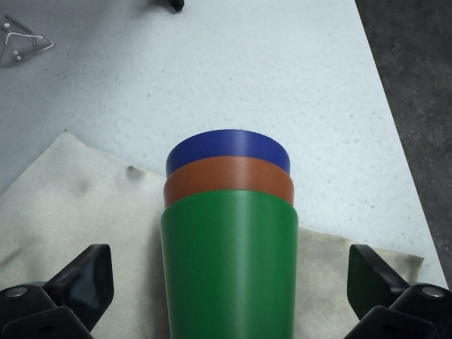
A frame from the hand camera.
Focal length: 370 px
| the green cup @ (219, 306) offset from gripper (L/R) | 0.5 centimeters to the left |
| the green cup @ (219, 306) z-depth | 15.7 centimeters |
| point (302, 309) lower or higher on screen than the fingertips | lower |
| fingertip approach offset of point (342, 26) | 32.5 centimeters |
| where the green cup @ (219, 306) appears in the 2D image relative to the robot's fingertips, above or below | below |
